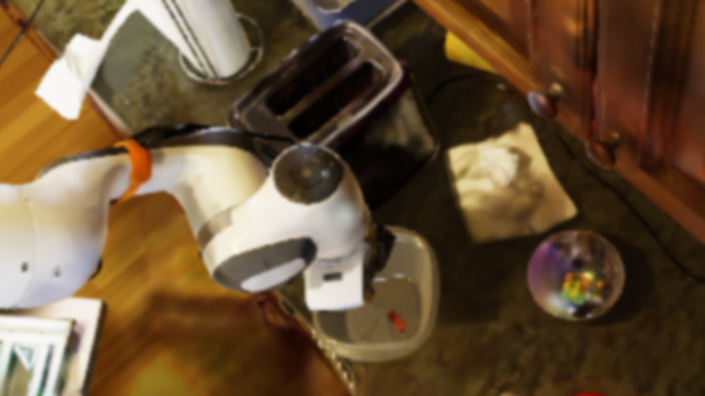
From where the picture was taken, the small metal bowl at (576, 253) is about 1.5 meters away.
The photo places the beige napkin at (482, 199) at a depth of 1.6 meters.
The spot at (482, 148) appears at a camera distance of 1.6 meters.
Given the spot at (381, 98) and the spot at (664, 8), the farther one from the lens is the spot at (381, 98).
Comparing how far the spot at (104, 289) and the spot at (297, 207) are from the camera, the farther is the spot at (104, 289).
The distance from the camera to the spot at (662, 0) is 0.7 meters.
